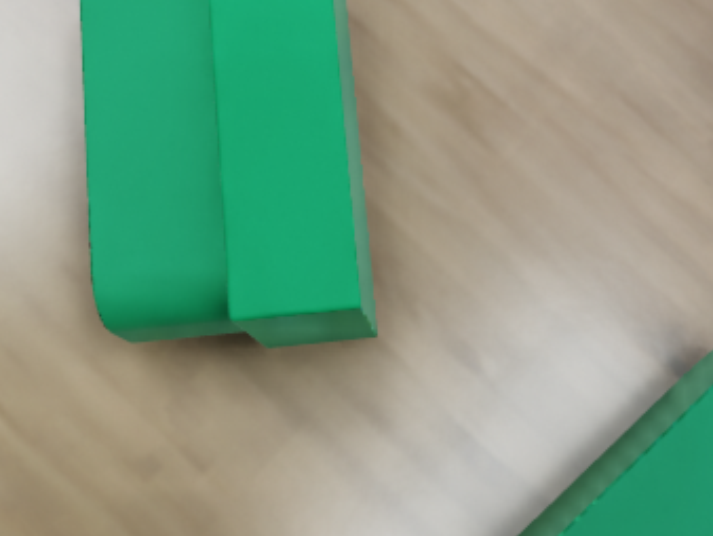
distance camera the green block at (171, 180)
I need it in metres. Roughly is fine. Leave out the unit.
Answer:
0.18
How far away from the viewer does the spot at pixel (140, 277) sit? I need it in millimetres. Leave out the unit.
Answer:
175
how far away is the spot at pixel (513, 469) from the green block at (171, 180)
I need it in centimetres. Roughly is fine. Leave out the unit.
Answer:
7
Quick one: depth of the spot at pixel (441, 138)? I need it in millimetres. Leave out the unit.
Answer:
211
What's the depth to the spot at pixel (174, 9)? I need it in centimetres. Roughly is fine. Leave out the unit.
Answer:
18
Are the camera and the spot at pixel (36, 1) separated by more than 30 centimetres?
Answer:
No
